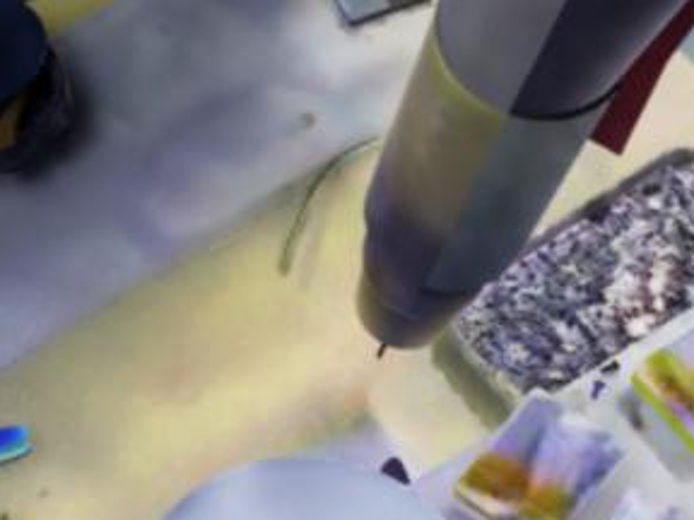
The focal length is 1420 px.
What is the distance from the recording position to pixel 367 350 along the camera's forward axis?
38.8 centimetres

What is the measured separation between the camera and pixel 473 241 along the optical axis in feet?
0.931

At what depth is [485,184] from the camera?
26.4 cm

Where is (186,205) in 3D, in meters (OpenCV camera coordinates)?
(-0.046, -0.016, 0.410)

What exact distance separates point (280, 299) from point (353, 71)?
0.081 meters

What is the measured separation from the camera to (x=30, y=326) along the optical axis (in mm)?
390

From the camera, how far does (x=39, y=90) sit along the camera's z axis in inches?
16.81

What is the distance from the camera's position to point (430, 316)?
0.324 m

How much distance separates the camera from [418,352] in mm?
388

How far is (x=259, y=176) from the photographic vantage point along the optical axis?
0.415 m

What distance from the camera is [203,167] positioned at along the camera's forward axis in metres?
0.417

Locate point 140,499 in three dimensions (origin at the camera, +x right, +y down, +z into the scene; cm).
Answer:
(-5.4, 6.3, 36.6)

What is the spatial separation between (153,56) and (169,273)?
7.7 cm

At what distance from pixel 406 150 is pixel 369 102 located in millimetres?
158

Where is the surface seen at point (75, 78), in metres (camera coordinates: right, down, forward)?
(-0.083, -0.055, 0.433)
